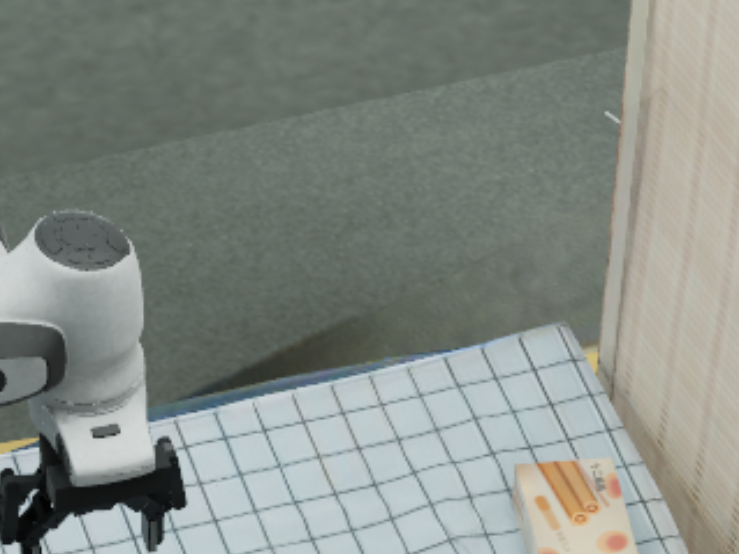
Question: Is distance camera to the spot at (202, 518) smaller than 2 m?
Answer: No

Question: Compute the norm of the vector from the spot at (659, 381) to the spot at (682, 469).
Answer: 0.09 m

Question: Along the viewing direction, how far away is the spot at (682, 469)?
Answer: 3.83 m

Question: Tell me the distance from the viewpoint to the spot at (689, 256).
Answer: 3.69 m

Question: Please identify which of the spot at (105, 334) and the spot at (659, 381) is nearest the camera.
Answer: The spot at (105, 334)

